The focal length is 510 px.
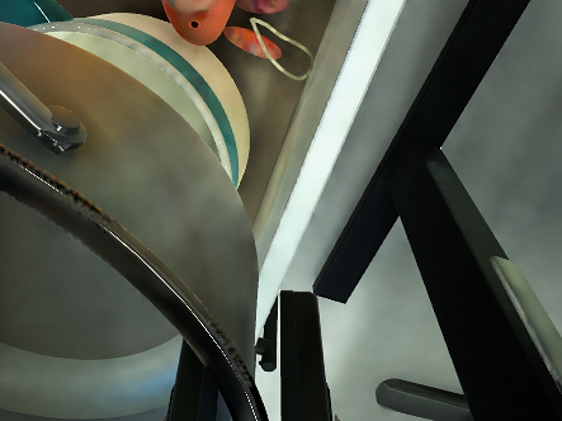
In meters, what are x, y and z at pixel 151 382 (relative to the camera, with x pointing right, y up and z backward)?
(-0.039, -0.051, -0.152)

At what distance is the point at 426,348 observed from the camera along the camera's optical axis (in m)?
1.06

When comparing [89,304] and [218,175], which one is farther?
[89,304]

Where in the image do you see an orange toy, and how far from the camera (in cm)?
(212,6), 20.8 cm

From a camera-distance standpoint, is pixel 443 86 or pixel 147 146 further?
pixel 443 86

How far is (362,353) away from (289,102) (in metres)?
0.90

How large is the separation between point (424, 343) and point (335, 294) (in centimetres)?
26.0

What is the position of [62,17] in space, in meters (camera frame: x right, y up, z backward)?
(-0.087, 0.077, -0.202)

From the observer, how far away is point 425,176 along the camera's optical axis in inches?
26.44

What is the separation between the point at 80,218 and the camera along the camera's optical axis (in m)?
0.06

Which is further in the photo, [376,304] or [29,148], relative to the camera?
[376,304]

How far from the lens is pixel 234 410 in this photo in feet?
0.23

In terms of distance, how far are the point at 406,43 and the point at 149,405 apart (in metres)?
0.68

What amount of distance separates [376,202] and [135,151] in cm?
76.6

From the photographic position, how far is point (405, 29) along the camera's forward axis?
0.71 meters

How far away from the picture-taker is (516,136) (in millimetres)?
795

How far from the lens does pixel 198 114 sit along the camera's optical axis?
0.26 metres

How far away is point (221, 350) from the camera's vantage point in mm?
64
